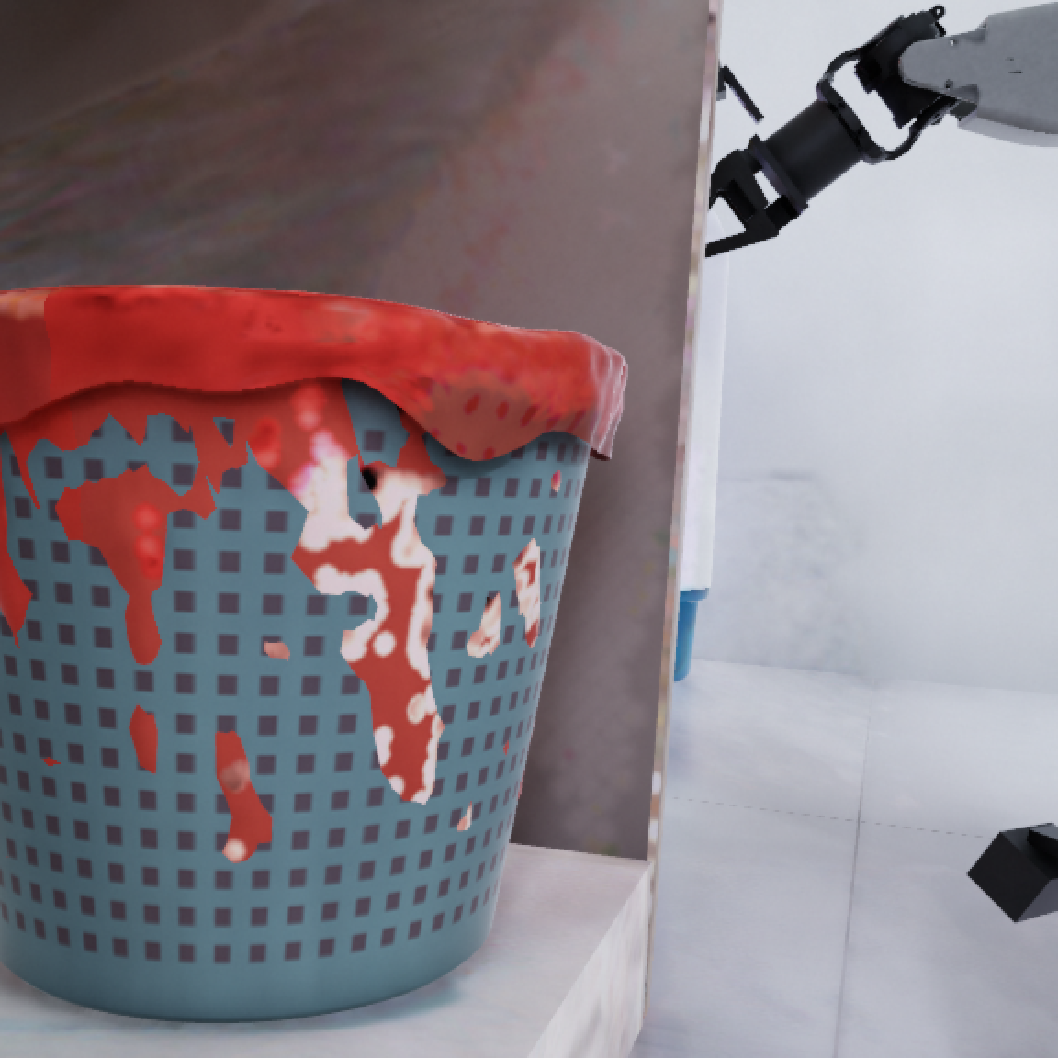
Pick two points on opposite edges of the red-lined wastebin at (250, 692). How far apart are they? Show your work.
Physical span ≈ 23.9 cm
Edge pixels: (250, 288), (250, 1023)
Span in the image = 1023 − 288 = 735 px
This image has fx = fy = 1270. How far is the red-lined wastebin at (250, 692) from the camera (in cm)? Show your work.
Depth = focal length × physical span ÷ span in the image = 1270 × 23.9 ÷ 735 = 41.3 cm
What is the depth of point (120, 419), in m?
0.379
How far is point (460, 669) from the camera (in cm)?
43.1
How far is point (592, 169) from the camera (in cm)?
61.8
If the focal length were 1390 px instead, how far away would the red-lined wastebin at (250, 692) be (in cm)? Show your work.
Depth = focal length × physical span ÷ span in the image = 1390 × 23.9 ÷ 735 = 45.2 cm
